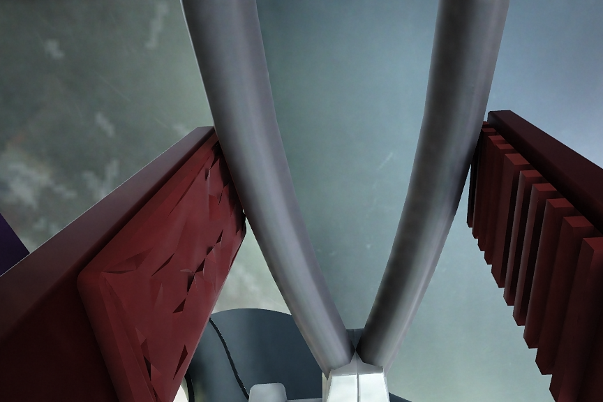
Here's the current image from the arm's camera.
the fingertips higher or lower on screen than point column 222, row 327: higher
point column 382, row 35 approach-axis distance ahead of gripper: 0.259 m
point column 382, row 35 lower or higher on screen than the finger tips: higher
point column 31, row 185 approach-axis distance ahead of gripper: 0.239 m
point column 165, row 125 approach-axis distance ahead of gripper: 0.232 m
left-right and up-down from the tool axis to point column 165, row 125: 0.139 m left, 0.059 m down
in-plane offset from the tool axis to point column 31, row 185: 0.262 m left, 0.112 m down
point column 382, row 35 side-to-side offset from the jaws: 0.022 m right
